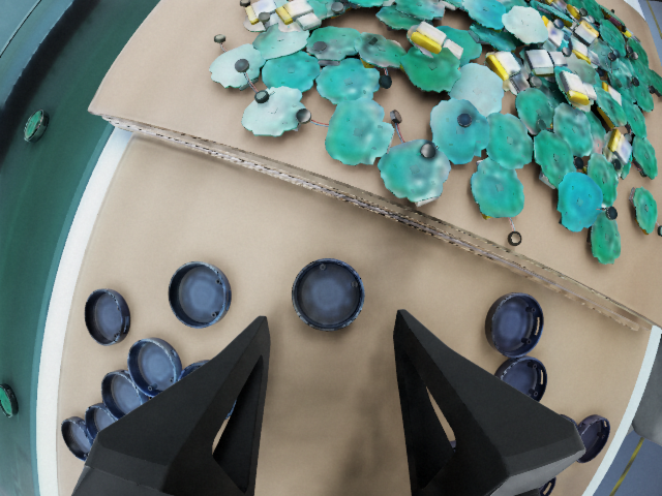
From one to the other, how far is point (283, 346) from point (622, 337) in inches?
7.72

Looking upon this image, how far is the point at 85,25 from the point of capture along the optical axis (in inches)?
7.34

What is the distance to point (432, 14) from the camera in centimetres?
11.6

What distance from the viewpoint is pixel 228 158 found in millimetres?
139

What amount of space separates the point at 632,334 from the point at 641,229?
0.069 m

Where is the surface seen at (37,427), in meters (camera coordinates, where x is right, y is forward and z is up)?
(-0.226, 0.135, -0.138)

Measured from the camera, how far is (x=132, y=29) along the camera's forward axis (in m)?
0.178

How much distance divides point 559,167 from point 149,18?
0.788 feet

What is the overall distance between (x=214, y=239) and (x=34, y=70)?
322 millimetres

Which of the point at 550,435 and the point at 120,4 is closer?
the point at 550,435

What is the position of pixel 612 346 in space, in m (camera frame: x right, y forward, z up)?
(0.165, 0.124, -0.058)

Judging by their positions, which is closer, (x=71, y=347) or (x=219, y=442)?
(x=219, y=442)

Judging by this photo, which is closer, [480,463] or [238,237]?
[480,463]

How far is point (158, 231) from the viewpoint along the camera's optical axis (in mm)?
142

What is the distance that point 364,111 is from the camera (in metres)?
0.109

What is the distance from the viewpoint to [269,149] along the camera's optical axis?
12.0 centimetres

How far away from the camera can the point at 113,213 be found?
0.145 metres

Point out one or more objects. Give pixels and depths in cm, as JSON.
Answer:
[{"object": "dark housing", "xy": [337, 290], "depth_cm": 13.3}, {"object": "circuit board", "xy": [354, 125], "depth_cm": 11.1}]
